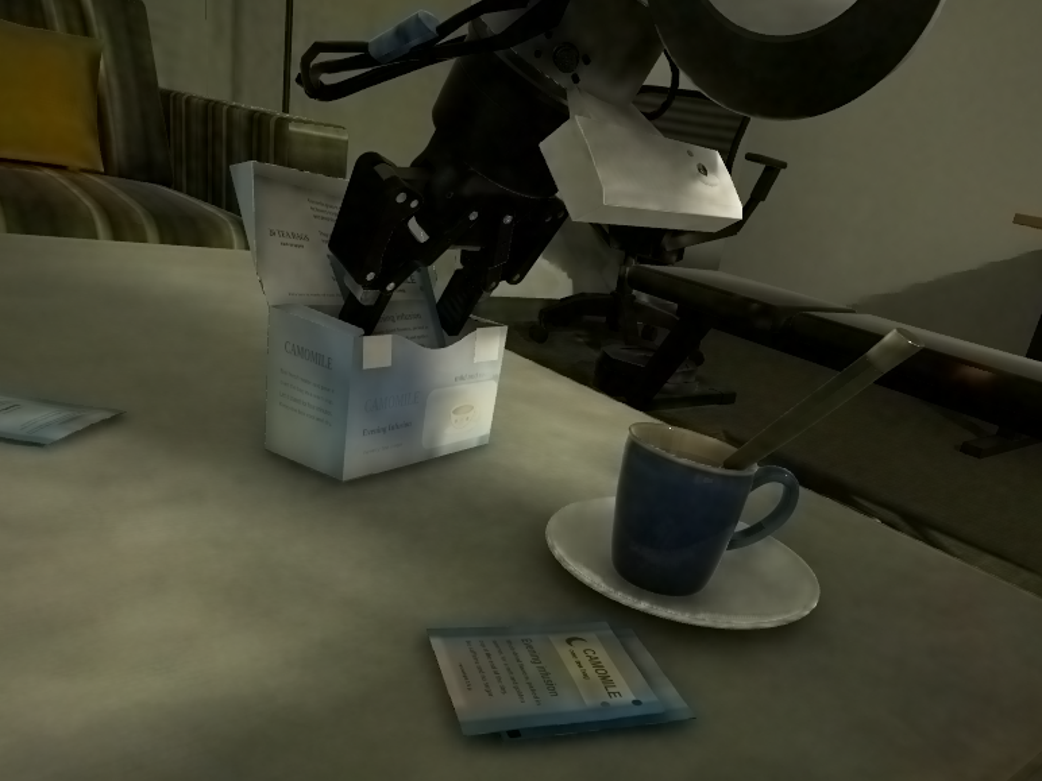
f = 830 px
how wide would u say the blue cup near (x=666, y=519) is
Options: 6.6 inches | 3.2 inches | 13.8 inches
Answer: 3.2 inches
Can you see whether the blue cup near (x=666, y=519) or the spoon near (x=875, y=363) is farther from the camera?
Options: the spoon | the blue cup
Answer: the blue cup
